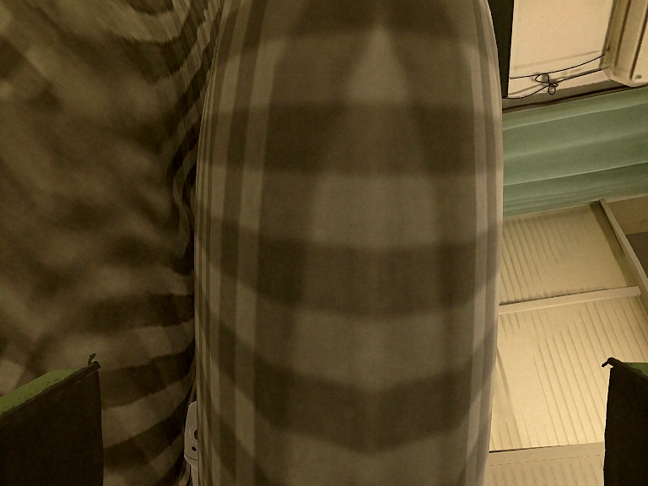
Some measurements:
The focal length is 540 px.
Length of the straight line joining the spot at pixel (298, 193) and the spot at pixel (53, 39)?
Options: 161 millimetres | 248 millimetres
=> 161 millimetres
Length of the straight line joining the spot at pixel (218, 400) and the spot at pixel (317, 126)?
Options: 127 millimetres | 65 millimetres
=> 65 millimetres
Length of the straight line joining the spot at pixel (126, 387) and the spot at pixel (415, 8)?
Options: 120 millimetres | 192 millimetres | 75 millimetres
=> 192 millimetres
Verify: the spot at pixel (218, 400) has smaller depth from the camera than the spot at pixel (53, 39).
Options: Yes | No
=> Yes
Camera distance of the spot at pixel (62, 71)?
Options: 197 millimetres | 70 millimetres | 118 millimetres
=> 197 millimetres
